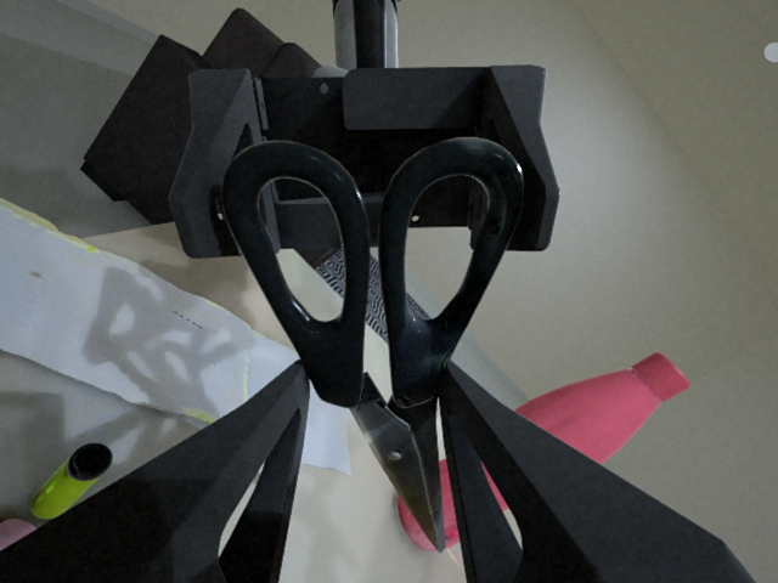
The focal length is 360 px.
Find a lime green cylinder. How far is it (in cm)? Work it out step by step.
Pixel: (100, 462)
Edge pixels: (35, 516), (106, 445)
Size in the image = sqrt((106 - 35)^2 + (516 - 445)^2) = 100 px
Real size: about 5.0 cm
Depth = focal length * real size / size in the image = 360 * 5.0 / 100 = 18.0 cm
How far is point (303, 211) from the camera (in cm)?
15.2
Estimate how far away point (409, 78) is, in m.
0.130
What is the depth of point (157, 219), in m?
1.423
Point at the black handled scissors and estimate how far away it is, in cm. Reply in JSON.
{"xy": [426, 361], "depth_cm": 10.4}
